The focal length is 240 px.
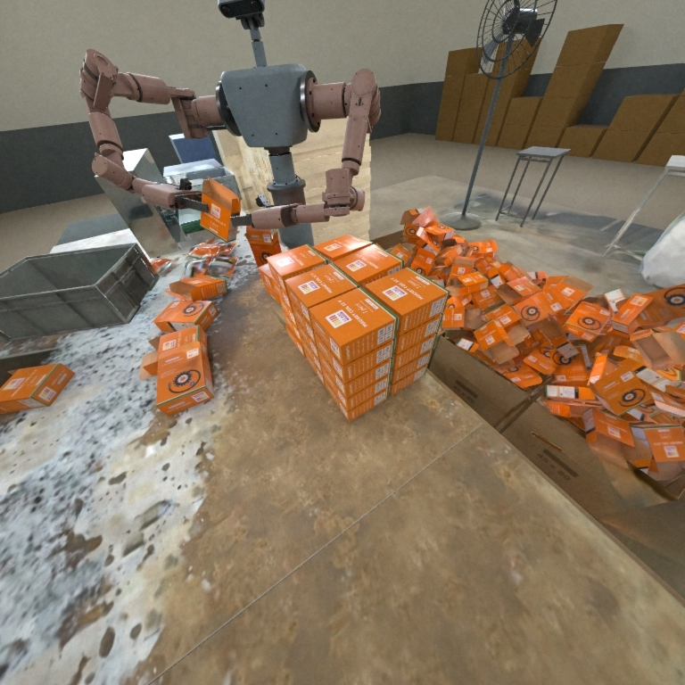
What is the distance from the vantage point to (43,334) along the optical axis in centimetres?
80.6

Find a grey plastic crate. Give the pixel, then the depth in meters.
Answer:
(82, 279), 0.964 meters

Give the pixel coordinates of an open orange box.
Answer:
(198, 334)

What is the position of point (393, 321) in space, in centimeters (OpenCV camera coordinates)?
(8.0, -3.3, 37.9)

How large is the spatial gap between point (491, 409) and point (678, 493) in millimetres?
555

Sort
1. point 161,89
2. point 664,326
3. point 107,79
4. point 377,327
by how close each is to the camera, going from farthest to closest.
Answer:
point 161,89 > point 664,326 > point 107,79 > point 377,327

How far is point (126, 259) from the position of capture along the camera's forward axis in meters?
0.856

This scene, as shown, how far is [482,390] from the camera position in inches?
46.60

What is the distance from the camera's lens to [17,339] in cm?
80.0

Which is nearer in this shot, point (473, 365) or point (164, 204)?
point (164, 204)

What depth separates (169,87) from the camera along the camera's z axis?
0.932 metres

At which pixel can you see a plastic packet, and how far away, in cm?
[218, 265], 97.0 cm

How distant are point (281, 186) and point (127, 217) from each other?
64.4 centimetres

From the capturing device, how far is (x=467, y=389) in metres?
1.263

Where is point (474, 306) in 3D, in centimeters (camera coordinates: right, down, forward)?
(66.5, -18.1, 122.0)

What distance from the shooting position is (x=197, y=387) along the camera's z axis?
560 millimetres

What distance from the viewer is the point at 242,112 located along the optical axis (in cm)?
92.1

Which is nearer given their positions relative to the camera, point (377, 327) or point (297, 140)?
point (377, 327)

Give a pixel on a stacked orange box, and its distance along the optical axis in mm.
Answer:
[345, 316], 388 mm

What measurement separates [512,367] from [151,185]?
1536 mm

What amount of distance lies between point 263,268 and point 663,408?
4.475 feet
